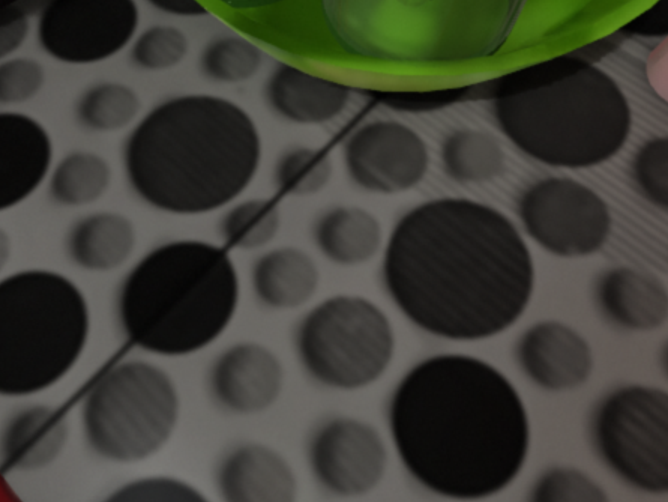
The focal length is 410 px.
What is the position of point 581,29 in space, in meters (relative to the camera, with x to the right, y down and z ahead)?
(0.069, -0.063, 0.123)

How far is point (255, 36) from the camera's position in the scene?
118 millimetres

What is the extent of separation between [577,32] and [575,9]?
1.32 inches

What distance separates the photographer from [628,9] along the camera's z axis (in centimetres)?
12.6

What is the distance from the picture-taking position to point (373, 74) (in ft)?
0.39

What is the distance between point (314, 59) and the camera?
0.12 meters

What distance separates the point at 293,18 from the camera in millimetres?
141

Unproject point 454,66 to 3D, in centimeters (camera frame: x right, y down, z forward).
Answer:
(3.2, -5.1, 11.8)

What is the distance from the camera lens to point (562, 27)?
14.0cm

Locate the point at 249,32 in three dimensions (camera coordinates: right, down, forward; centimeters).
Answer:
(-2.6, -6.4, 11.9)

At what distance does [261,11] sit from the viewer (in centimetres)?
14.2

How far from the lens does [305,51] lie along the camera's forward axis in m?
0.12

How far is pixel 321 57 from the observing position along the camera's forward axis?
0.385 feet
